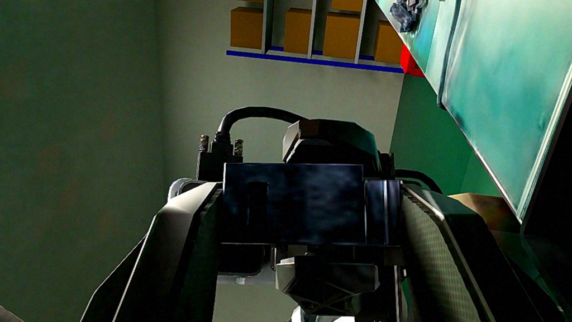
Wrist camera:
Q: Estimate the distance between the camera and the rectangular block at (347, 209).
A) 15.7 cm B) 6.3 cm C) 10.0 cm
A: C) 10.0 cm
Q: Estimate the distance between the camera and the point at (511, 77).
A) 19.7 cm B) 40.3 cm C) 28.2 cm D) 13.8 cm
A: C) 28.2 cm
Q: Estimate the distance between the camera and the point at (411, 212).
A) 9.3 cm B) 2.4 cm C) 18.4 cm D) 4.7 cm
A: A) 9.3 cm
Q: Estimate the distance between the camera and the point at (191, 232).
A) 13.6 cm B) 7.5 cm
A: B) 7.5 cm
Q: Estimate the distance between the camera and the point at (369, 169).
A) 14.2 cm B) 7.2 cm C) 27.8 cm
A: A) 14.2 cm
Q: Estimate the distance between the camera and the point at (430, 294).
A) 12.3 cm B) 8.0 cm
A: B) 8.0 cm
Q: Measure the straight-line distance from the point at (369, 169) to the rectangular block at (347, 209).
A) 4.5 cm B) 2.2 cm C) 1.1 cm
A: A) 4.5 cm
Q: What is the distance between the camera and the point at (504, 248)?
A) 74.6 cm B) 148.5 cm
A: B) 148.5 cm
